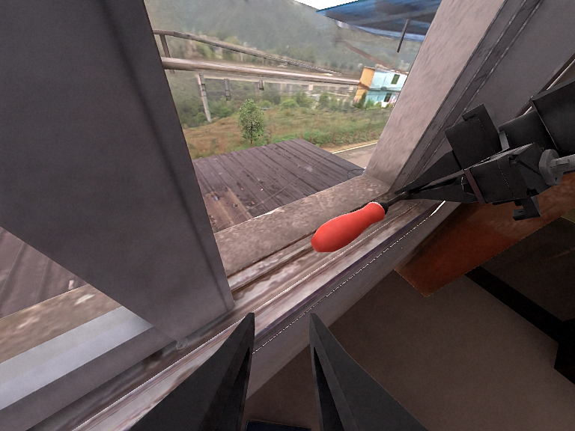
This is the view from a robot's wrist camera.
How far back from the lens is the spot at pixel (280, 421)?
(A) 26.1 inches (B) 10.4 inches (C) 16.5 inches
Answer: A
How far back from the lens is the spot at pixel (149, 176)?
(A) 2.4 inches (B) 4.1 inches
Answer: A
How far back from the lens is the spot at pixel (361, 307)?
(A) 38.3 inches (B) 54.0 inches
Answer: A
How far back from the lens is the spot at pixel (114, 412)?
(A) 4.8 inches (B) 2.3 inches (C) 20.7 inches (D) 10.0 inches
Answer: A
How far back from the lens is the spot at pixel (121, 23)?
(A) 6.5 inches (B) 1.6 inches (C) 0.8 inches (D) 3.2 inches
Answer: B
